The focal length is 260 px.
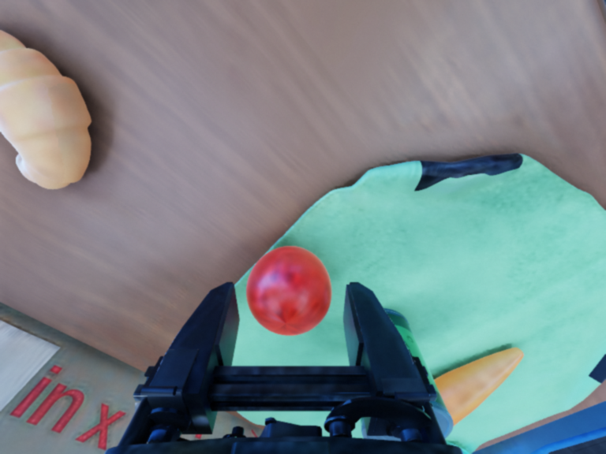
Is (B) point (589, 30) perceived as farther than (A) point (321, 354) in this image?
No

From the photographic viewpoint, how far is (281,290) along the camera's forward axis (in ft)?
0.37

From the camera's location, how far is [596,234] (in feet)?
0.48

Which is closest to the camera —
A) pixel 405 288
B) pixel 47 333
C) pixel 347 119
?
pixel 347 119

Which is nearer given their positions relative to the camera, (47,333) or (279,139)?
(279,139)

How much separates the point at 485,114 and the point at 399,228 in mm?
66

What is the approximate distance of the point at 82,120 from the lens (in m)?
0.11

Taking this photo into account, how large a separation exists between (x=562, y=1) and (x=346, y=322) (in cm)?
15.6

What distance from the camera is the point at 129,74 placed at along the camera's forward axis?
112 mm

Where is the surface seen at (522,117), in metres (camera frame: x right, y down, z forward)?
(0.102, -0.051, 0.120)

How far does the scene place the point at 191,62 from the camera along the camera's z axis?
110 millimetres

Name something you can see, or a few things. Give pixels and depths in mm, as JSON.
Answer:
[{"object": "red round toy fruit", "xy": [278, 283], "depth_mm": 114}, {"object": "orange carrot", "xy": [488, 373], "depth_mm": 181}, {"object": "curved toy food", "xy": [39, 92], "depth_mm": 96}]

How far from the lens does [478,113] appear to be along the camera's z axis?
11.9 cm

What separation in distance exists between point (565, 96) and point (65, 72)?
0.22m

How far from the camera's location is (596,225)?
0.14m

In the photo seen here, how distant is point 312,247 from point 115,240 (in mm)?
116

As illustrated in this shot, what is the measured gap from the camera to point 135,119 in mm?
121

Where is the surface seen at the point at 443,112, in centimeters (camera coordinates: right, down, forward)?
(6.5, -5.3, 11.9)
